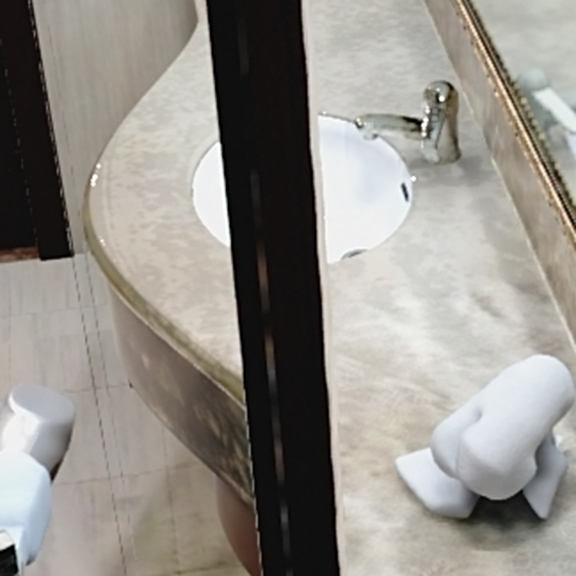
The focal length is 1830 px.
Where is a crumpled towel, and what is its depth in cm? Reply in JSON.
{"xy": [496, 456], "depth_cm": 199.1}
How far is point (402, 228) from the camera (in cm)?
262.7
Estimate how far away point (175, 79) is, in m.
3.057
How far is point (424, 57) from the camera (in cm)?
305.1
